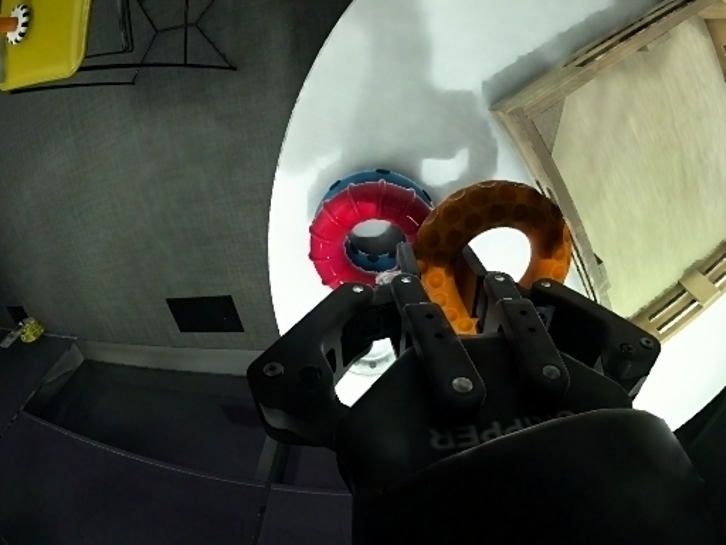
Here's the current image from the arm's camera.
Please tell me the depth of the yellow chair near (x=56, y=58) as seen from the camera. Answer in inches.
16.6 in

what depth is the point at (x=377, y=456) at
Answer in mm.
65 mm

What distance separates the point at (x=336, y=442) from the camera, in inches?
2.8 in

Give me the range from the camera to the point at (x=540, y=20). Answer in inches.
7.1 in

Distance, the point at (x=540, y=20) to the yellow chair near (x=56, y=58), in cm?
89.2 cm

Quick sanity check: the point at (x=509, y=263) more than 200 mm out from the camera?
Yep

